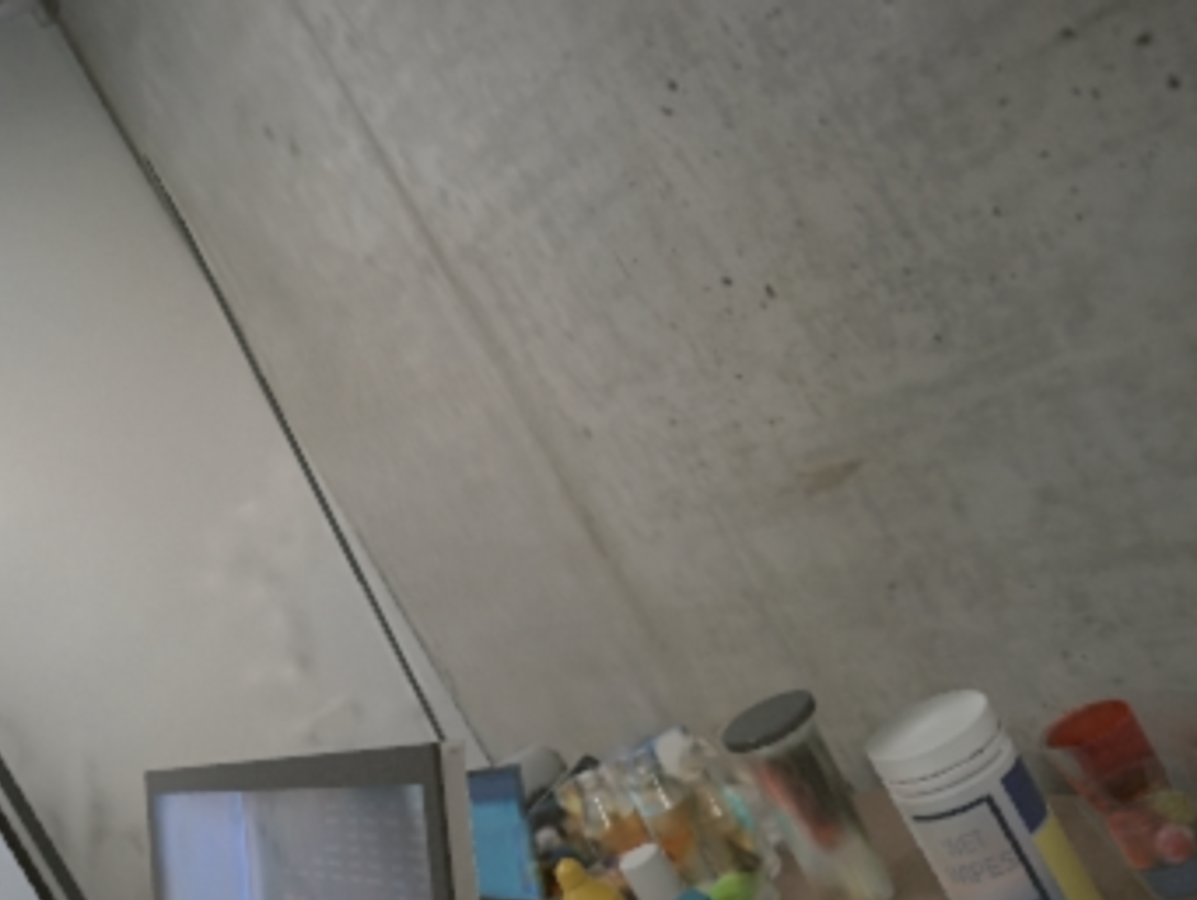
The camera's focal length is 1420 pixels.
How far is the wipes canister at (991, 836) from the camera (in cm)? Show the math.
Actual span ≈ 10.1 cm
Edge pixels: (935, 869), (1046, 805)
Span in the image = √((1046 − 935)² + (869 − 805)²) = 128 px
Distance from the camera = focal length × actual span ÷ span in the image = 1420 × 10.1 ÷ 128 = 112.0 cm
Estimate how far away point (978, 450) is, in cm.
126.1
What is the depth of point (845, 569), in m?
1.50
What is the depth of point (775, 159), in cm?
129.6
